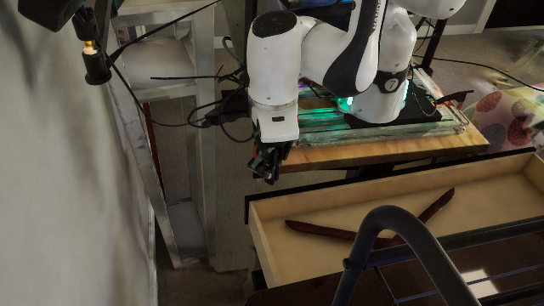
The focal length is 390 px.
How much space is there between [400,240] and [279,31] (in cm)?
52.8

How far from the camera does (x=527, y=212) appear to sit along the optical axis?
0.961 metres

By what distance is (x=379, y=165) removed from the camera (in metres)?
1.041

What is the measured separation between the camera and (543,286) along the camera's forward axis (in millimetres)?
504

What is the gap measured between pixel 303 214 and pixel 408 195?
277 mm

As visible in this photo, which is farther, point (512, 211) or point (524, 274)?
point (512, 211)

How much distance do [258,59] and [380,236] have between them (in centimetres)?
50.1

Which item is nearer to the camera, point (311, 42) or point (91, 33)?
point (91, 33)

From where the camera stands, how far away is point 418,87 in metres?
1.167

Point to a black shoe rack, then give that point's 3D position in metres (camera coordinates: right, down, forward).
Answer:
[433,252], at (0.087, 0.053, 0.211)

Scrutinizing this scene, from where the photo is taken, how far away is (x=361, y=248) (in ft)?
0.951

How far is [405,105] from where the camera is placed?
1.070m

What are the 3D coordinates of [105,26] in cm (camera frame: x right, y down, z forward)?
(-22.8, -17.3, 53.9)

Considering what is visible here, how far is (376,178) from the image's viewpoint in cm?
91.2

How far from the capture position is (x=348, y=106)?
1.020 m

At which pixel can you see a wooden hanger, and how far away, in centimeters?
(335, 235), 84.9 centimeters

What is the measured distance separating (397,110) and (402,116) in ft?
0.093

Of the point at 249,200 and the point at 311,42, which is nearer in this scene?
the point at 311,42

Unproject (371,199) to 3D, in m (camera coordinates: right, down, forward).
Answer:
(0.240, 0.112, 0.946)
